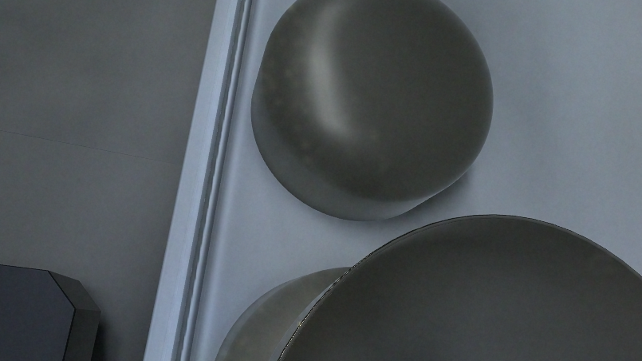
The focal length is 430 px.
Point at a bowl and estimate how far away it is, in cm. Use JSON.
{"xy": [354, 140], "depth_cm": 19.1}
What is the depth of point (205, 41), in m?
1.230
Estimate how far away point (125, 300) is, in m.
1.019
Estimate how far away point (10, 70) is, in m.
1.097
